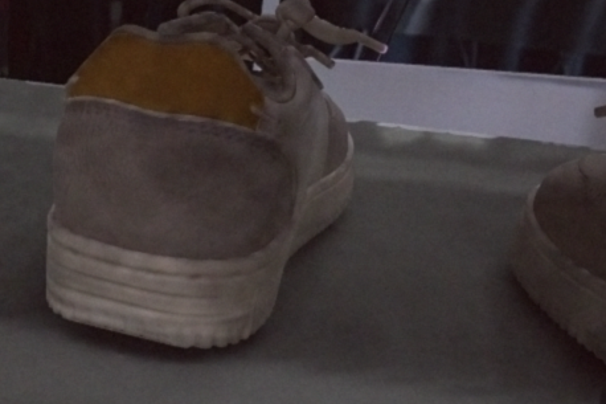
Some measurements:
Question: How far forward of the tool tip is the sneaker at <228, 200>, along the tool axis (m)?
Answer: 0.087 m.

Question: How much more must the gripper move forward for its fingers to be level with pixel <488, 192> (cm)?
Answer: 22.0 cm.

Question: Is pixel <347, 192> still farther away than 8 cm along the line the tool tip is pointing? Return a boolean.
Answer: True

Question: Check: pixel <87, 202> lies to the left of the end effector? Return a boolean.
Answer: True

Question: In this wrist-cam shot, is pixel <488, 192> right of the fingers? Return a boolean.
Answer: True

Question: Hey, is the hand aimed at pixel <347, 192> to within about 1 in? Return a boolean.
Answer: False

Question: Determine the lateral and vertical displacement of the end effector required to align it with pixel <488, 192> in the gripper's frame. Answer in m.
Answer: Right by 0.100 m and down by 0.033 m.

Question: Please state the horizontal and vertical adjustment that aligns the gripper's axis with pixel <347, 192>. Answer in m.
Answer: Right by 0.042 m and down by 0.025 m.

